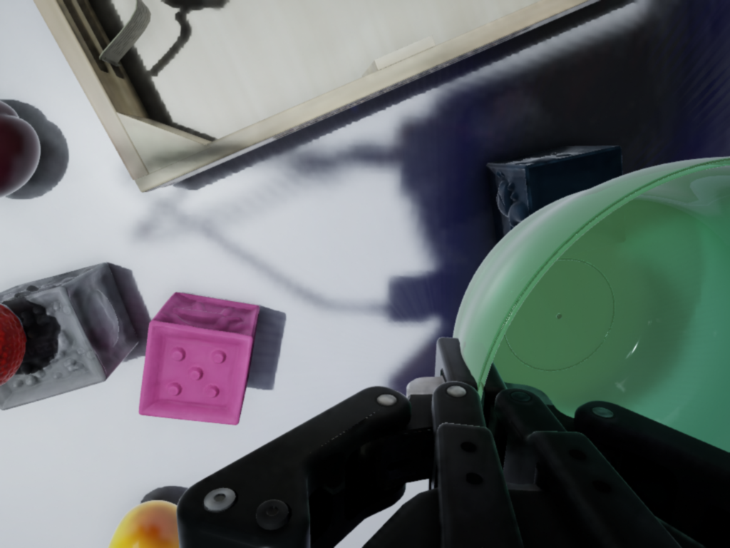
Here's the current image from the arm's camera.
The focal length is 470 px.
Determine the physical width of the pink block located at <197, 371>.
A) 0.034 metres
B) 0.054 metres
B
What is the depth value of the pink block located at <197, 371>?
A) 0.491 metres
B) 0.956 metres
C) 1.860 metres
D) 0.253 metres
D
